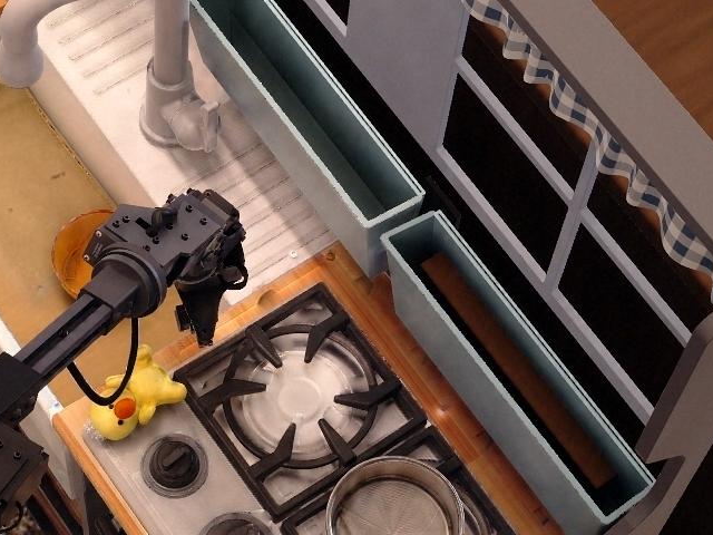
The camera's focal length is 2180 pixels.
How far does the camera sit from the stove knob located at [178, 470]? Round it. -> approximately 156 cm
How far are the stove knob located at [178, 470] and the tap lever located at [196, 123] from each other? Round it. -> approximately 27 cm
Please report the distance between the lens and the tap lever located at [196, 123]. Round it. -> approximately 165 cm
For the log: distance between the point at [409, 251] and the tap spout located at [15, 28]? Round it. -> approximately 31 cm
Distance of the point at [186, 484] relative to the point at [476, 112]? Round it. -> approximately 39 cm
